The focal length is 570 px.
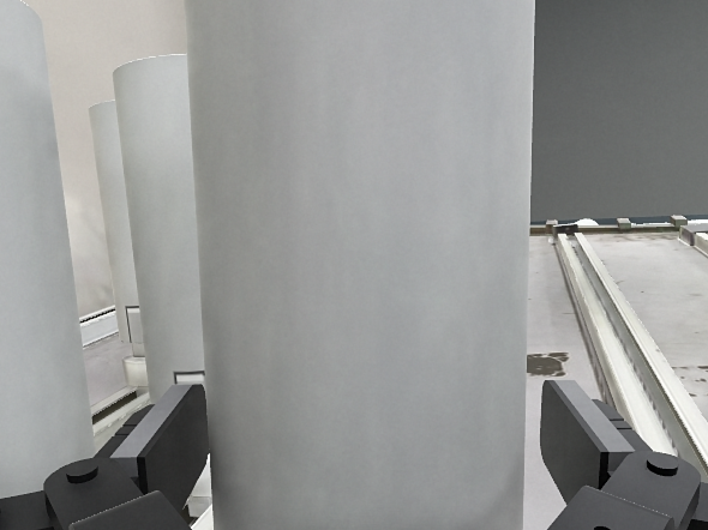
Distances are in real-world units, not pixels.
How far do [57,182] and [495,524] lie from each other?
0.434ft

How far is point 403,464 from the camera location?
4.04 inches

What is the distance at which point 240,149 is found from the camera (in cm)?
10.1

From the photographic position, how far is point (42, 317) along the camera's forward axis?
0.137 metres

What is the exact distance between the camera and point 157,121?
0.245 metres

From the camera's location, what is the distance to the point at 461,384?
104mm

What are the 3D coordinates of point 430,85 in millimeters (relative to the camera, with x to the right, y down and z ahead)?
(13, -30, 94)

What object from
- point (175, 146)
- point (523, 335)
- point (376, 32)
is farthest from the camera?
point (175, 146)

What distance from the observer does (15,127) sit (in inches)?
5.18

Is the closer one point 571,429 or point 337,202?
point 337,202

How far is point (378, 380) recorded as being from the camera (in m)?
0.100

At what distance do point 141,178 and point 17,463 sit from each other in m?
0.149

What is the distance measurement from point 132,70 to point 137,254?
0.081 metres

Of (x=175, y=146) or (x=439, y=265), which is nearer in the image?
(x=439, y=265)

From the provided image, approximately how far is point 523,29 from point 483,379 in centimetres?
6.7

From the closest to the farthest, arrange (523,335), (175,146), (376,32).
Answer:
(376,32) < (523,335) < (175,146)

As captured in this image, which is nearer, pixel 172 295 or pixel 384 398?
pixel 384 398

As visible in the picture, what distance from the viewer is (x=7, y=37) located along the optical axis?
131mm

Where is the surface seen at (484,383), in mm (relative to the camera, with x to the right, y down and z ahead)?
(25, 23, 107)

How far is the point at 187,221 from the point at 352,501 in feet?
0.566

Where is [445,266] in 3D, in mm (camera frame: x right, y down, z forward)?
(16, 0, 100)

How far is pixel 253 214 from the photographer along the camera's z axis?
10.2cm
